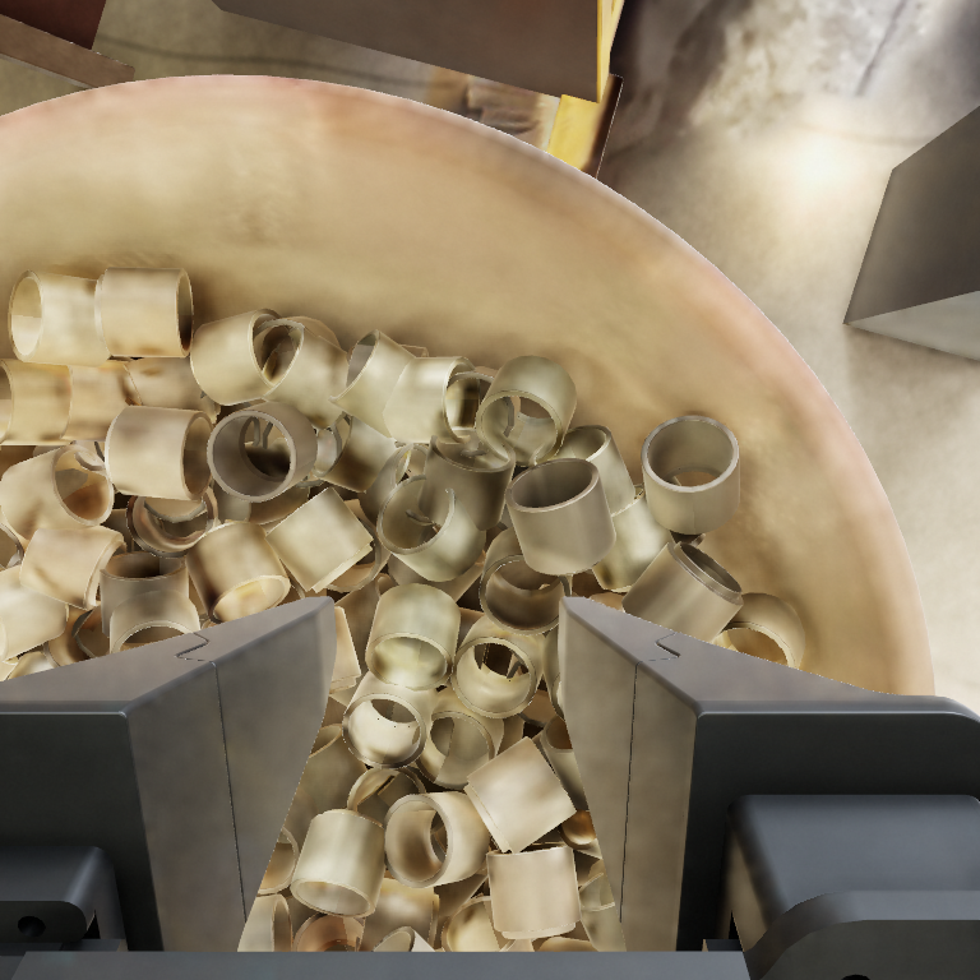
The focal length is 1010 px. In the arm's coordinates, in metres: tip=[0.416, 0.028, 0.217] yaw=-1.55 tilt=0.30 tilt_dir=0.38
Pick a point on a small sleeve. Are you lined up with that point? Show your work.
Small sleeve: at (546, 522)
Going straight down, the gripper lands at: (515, 510)
Offset right in the image ~ 0.011 m
Offset up in the image ~ 0.003 m
Image right, in the arm's axes = (cos(yaw), sin(yaw)) = (cos(-1.55), sin(-1.55)) = (0.021, -1.000)
Image up, in the arm's axes = (-sin(yaw), cos(yaw)) = (1.000, 0.021)
Move = offset right * image right + offset up * image up = 0.011 * (0.021, -1.000) + 0.003 * (1.000, 0.021) = (0.003, -0.011) m
New position = tip + move = (0.416, 0.028) + (0.003, -0.011) = (0.419, 0.017) m
Distance to move = sqrt(0.003**2 + (-0.011)**2) = 0.011 m
Lined up (within 0.02 m)? 0.011 < 0.02, so yes
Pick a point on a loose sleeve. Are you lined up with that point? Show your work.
Loose sleeve: at (153, 454)
Going straight down, the gripper lands at: (515, 510)
Offset right in the image ~ -0.099 m
Offset up in the image ~ 0.018 m
Image right, in the arm's axes = (cos(yaw), sin(yaw)) = (cos(-1.55), sin(-1.55)) = (0.021, -1.000)
Image up, in the arm's axes = (-sin(yaw), cos(yaw)) = (1.000, 0.021)
Move = offset right * image right + offset up * image up = -0.099 * (0.021, -1.000) + 0.018 * (1.000, 0.021) = (0.016, 0.099) m
New position = tip + move = (0.416, 0.028) + (0.016, 0.099) = (0.432, 0.127) m
Distance to move = sqrt(0.016**2 + 0.099**2) = 0.100 m
Lined up (within 0.02 m)? 0.100 >= 0.02, so no
